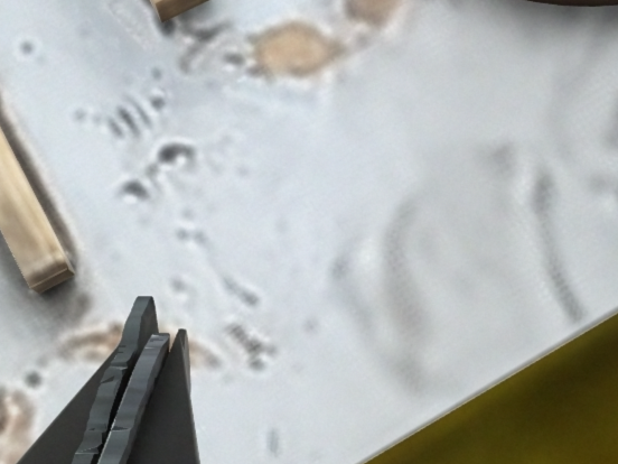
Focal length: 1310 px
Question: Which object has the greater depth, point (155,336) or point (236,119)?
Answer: point (236,119)

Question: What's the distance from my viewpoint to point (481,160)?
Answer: 0.279 m

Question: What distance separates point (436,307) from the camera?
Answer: 0.273 m

